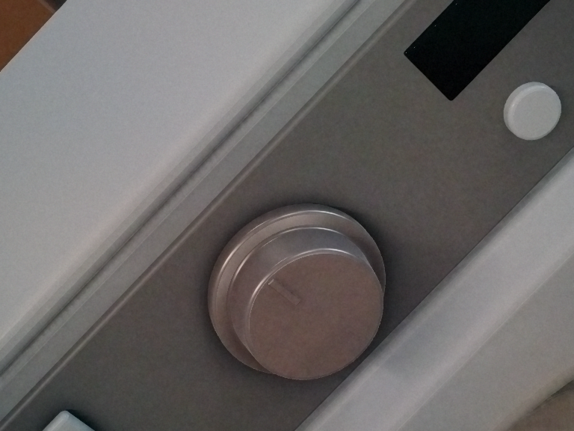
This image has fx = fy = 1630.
Operator: At what distance from the camera does the washing machine dial near column 315, row 258 appear in inches? Reply in plain English.
Robot: I'd say 16.6 inches.
Operator: Find the real distance, not the image one, between the washing machine dial near column 315, row 258 and the point at column 159, row 16. Use inches. Reply in plain English.
Robot: It's about 3.9 inches.
Operator: What distance is the point at column 159, row 16 from the camera at in inches? Reply in plain English.
Robot: It's roughly 18.7 inches from the lens.
Operator: Find the distance between the point at column 162, row 134 and the point at column 18, row 322. Use inches. Reply in plain English.
Robot: 2.4 inches or so.
Operator: Taking 30 inches as the threshold, is the point at column 162, row 134 beyond it from the camera? (Y/N)
Robot: N
Operator: Checking: how far is the point at column 471, row 147 from my camera right now in inches? Reply in plain English.
Robot: The camera is 17.5 inches from the point at column 471, row 147.
